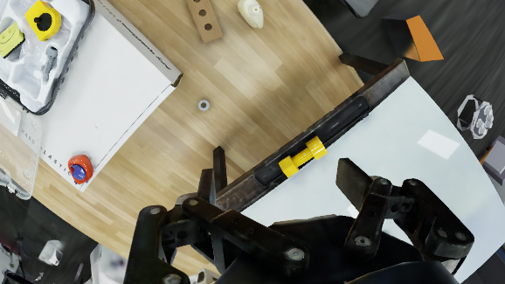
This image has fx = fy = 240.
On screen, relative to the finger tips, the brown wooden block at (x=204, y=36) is higher.
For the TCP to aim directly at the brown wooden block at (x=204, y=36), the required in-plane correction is 7cm to the left and 12cm up.
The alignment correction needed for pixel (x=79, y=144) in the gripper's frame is 32cm to the left and 6cm down.
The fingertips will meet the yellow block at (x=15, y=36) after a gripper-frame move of 37cm to the left, 15cm up and 16cm forward.
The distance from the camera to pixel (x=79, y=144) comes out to 41cm.
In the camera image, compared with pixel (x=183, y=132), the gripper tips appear lower.
